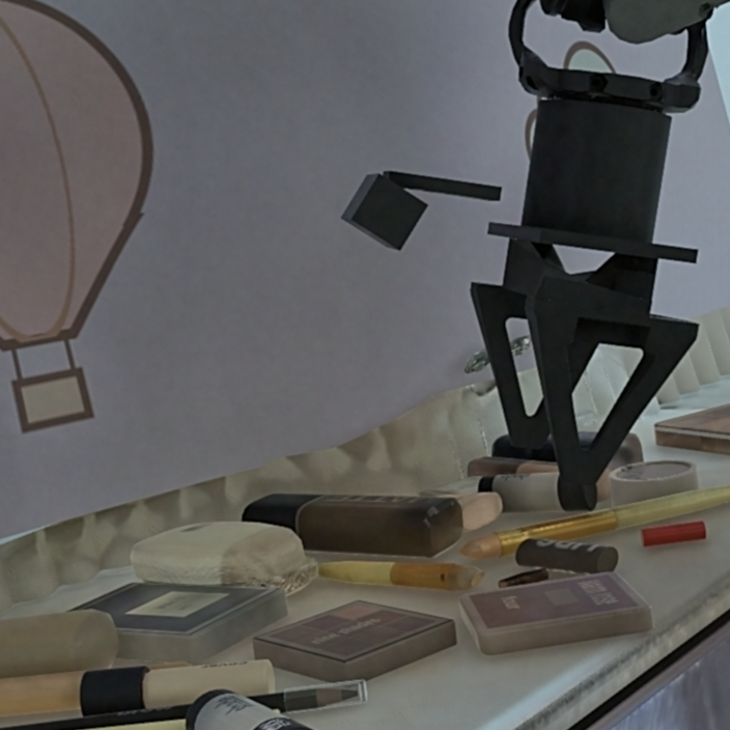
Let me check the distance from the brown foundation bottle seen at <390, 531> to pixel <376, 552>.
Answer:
Approximately 1.6 cm.
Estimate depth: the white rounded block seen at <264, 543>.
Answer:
Approximately 67.9 cm.
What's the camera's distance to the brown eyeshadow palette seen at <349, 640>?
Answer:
Approximately 56.9 cm.
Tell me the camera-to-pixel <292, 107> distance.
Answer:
Approximately 83.5 cm.
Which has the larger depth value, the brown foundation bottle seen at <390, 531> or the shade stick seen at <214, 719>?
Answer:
The brown foundation bottle.
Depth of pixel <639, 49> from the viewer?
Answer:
Approximately 111.1 cm.
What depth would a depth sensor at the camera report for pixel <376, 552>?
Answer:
Approximately 72.5 cm.
